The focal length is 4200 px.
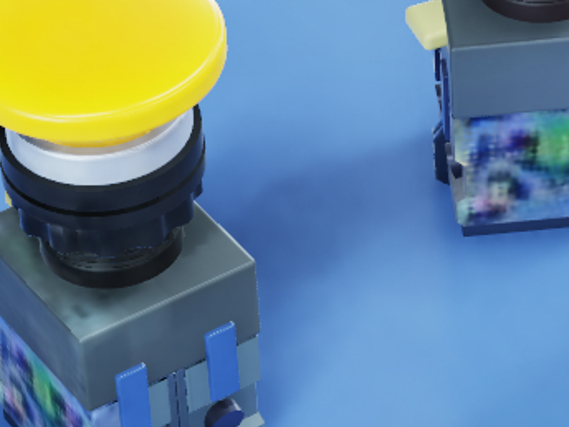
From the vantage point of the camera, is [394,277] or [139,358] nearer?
[139,358]

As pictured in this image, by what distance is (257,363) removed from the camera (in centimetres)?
61.6

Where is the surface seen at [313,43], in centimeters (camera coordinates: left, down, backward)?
(-0.5, -2.8, -70.5)

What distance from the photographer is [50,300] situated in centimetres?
60.0

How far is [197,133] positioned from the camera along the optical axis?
593 mm

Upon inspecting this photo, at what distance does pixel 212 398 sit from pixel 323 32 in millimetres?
111

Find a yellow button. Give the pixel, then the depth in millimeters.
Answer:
(141, 361), 602 millimeters

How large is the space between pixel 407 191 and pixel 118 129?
0.111 meters

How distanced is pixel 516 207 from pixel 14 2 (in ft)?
0.353

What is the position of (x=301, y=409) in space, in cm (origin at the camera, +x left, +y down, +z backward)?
(-0.3, 3.0, -63.6)

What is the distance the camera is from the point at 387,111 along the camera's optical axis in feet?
2.263

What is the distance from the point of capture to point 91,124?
571 mm

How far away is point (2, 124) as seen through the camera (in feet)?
1.890

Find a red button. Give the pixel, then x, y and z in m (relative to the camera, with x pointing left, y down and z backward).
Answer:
[520,134], at (-0.037, -0.012, -0.652)

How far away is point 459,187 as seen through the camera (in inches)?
26.05

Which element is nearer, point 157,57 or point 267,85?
point 157,57

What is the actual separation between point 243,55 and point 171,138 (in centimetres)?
11.9

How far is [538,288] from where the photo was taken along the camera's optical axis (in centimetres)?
65.4
